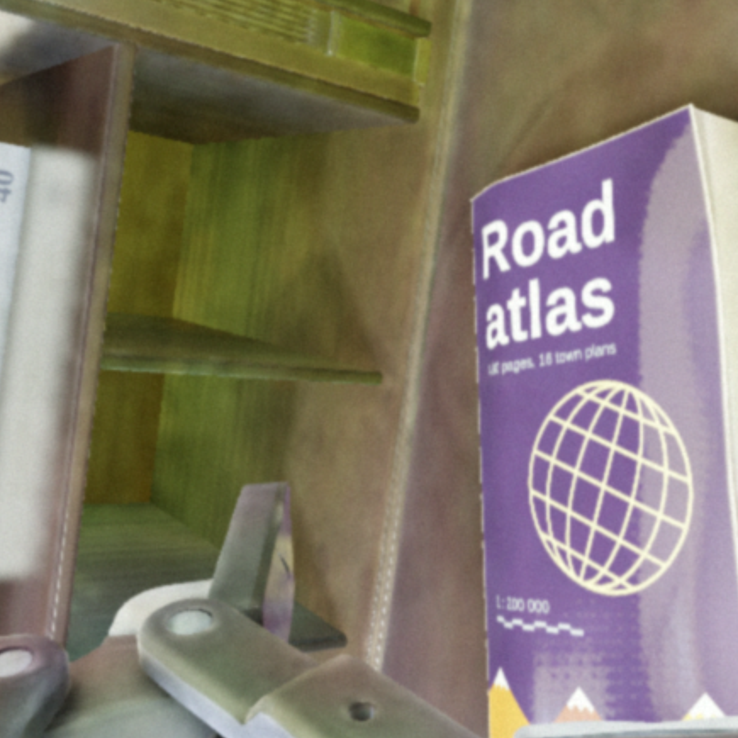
The z-distance from the camera to the book at column 677, row 503 is 26.4 centimeters.
When the spot at pixel column 107, row 72 and the spot at pixel column 195, row 703 are compared by distance to the camera, the closer is the spot at pixel column 195, row 703.
Comparing the spot at pixel column 80, row 72 with the spot at pixel column 615, row 472, the nearer to the camera is the spot at pixel column 615, row 472.
The depth at the spot at pixel column 268, row 521 is 14.0 centimeters.
The distance from the camera to the spot at pixel column 253, row 587 is 12.4 centimeters.
